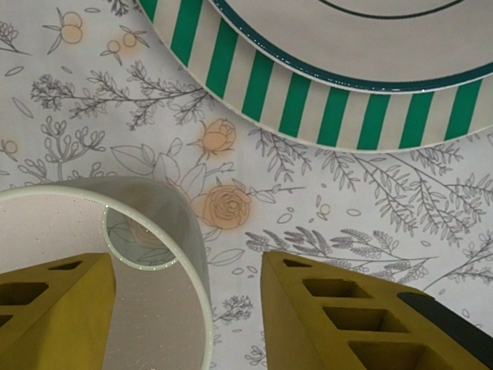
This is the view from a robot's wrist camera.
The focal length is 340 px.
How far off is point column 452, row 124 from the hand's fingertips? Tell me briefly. It measures 151 mm.
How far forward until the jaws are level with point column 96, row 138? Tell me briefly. 115 mm along the approach axis.
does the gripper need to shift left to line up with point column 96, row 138 Yes.
